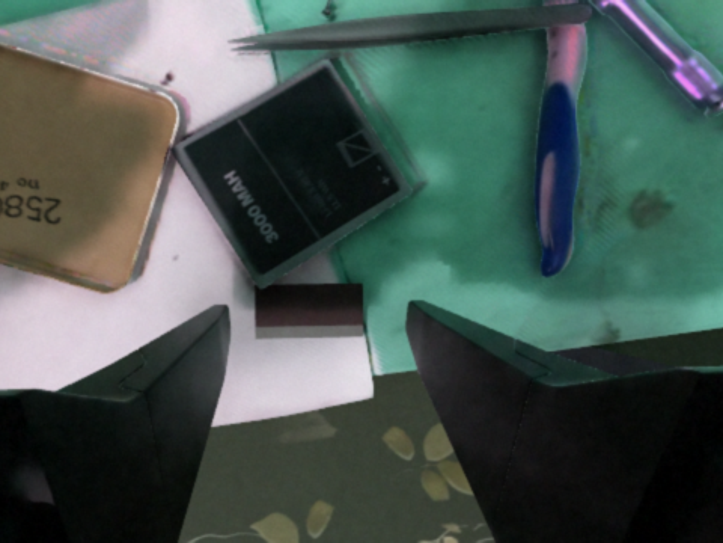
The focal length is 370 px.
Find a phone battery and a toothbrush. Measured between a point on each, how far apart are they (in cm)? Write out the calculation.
Phone battery: pixel (305, 177), depth ≈ 14.5 cm
Toothbrush: pixel (564, 148), depth ≈ 14.6 cm
Difference in the image plane ≈ 10.2 cm
Depth difference = 14.6 − 14.5 = 0.1 cm
Straight-line distance = √(difference in the image plane² + depth difference²) = √(10.2² + 0.1²) = 10.2 cm
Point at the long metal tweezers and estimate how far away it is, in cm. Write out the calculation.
Position in the image: (291, 39)
Edge pixels: (244, 45), (591, 10)
Size in pixels = √((591 − 244)² + (45 − 10)²) = 349 px
Physical size ≈ 13.4 cm
Depth = focal length × physical size ÷ size in pixels = 370 × 13.4 ÷ 349 = 14.2 cm
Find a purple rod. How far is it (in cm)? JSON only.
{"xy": [716, 97], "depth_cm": 14.8}
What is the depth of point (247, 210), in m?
0.142
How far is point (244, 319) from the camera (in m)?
0.149
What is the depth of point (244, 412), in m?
0.149
